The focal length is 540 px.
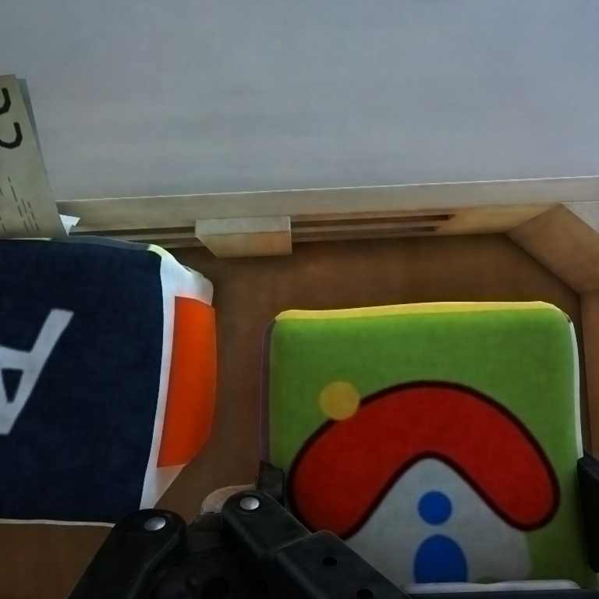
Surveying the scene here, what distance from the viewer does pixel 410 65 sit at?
23.7 cm

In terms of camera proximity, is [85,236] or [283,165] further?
[283,165]

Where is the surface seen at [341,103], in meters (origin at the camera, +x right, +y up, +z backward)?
(0.018, 0.085, -0.236)

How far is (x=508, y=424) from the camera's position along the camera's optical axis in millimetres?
131

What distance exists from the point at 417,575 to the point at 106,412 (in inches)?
3.38

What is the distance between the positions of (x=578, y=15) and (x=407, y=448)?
0.218 meters

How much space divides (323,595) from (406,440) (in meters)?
0.056

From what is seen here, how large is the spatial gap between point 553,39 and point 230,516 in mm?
240

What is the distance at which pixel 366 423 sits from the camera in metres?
0.130

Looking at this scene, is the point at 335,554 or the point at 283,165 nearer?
the point at 335,554

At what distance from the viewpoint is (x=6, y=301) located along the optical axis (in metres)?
0.142

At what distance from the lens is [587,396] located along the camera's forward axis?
0.222 meters

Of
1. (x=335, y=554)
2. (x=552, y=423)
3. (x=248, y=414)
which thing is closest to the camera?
(x=335, y=554)

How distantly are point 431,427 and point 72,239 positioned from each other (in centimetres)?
10.5

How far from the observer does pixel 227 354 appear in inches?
8.76

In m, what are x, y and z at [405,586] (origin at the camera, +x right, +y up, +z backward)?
(0.018, -0.048, -0.091)

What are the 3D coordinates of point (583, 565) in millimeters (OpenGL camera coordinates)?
(66, -62, -126)

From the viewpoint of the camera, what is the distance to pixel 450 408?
13.1 centimetres

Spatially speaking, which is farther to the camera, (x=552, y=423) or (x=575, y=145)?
(x=575, y=145)

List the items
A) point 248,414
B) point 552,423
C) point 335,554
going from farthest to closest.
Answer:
point 248,414 > point 552,423 > point 335,554

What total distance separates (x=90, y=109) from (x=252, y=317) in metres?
0.116

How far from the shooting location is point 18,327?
0.142 metres

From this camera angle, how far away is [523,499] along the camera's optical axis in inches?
5.03
